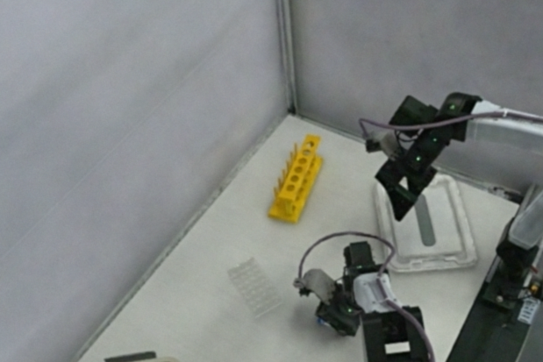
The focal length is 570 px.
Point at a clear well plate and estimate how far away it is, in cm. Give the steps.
Pixel: (236, 273)
Endpoints: (239, 263), (270, 309)
Size in pixels = √((270 − 239)² + (309 − 263)²) = 55 px
Actual size ≈ 13.8 cm
Distance = focal length × actual size ÷ size in pixels = 570 × 13.8 ÷ 55 = 143.0 cm
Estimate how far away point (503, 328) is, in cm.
127.9
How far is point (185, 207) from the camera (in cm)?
151.4
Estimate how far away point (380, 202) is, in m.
1.485
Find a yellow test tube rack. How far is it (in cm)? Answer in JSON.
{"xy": [286, 195], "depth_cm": 142.2}
